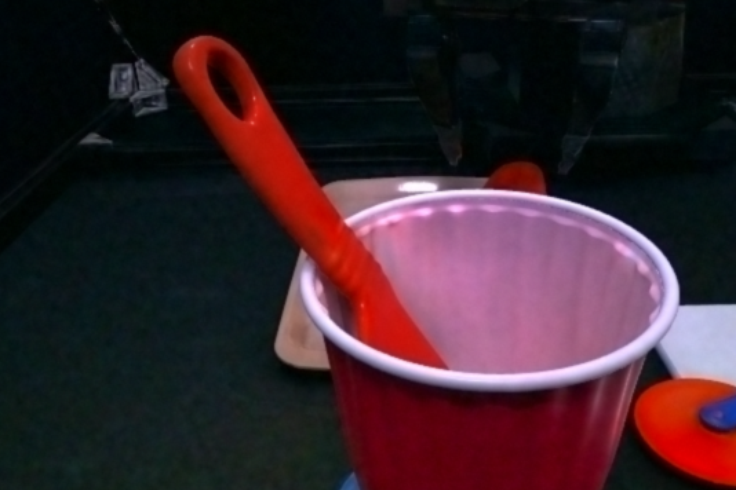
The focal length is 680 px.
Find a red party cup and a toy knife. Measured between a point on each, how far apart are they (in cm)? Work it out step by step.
Red party cup: pixel (540, 318), depth ≈ 23.3 cm
Toy knife: pixel (354, 264), depth ≈ 19.6 cm
Offset in the image plane ≈ 6.5 cm
Depth offset = 23.3 - 19.6 = 3.7 cm
Distance = √(offset in the image plane² + depth offset²) = √(6.5² + 3.7²) = 7.5 cm
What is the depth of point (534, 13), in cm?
36.7
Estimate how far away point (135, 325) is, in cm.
36.1
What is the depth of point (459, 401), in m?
0.153
